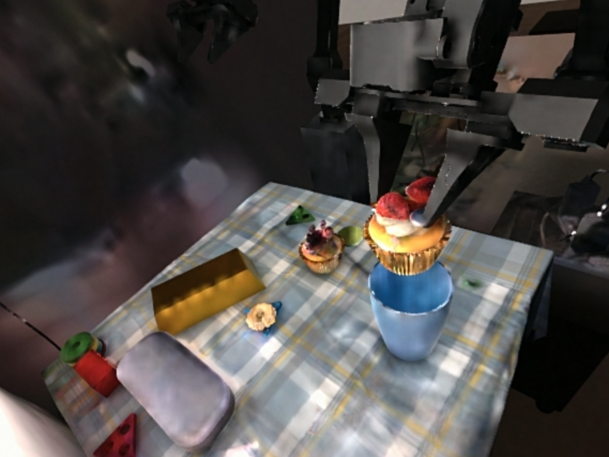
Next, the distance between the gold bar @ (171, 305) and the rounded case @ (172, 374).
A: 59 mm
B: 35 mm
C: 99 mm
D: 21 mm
C
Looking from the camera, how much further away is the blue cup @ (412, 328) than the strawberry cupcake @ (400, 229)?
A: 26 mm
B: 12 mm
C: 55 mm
C
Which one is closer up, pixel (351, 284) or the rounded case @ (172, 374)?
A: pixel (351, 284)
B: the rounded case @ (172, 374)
B
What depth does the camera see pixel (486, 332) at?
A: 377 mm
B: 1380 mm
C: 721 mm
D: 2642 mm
A
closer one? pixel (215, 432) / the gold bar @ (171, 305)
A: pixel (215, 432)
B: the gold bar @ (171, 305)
A
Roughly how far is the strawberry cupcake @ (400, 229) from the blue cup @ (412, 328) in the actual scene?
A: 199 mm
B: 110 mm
B
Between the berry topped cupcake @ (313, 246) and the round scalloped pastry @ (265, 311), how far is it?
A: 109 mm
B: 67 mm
A
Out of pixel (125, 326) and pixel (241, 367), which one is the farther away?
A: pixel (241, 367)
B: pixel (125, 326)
B
